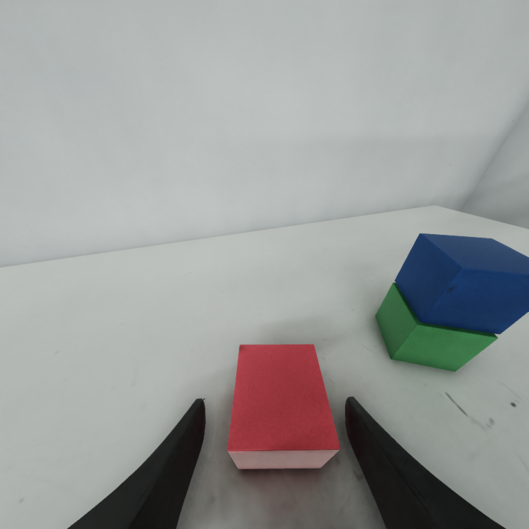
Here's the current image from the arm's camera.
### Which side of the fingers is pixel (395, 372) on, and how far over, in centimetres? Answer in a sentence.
Lining my fingers up with pixel (395, 372) takes a sideways move of 10.5 centimetres right.

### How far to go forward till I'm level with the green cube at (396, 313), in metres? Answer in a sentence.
The green cube at (396, 313) lies ahead of the gripper tips, along the gripper axis, by 0.054 metres.

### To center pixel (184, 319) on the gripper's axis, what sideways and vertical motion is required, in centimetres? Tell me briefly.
Go 9.5 centimetres left and 1.9 centimetres up.

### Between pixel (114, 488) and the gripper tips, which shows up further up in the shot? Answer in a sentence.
In the shot, the gripper tips appear further up.

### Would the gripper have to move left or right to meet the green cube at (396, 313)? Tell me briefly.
The green cube at (396, 313) lies to the gripper's right.

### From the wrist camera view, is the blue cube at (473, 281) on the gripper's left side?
No.

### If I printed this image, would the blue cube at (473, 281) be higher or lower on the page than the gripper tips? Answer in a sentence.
The blue cube at (473, 281) is higher in the image.

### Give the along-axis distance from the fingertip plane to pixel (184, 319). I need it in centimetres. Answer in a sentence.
The gripper's remaining advance to be level with pixel (184, 319) is 9.0 centimetres.

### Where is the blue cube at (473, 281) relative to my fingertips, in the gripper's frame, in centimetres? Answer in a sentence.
It's 12.0 centimetres right, 8.2 centimetres up and 0.8 centimetres forward in the gripper's frame.

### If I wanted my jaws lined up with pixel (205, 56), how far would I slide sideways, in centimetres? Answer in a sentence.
The horizontal offset in the image from the tool tip to pixel (205, 56) is 8.4 centimetres left.

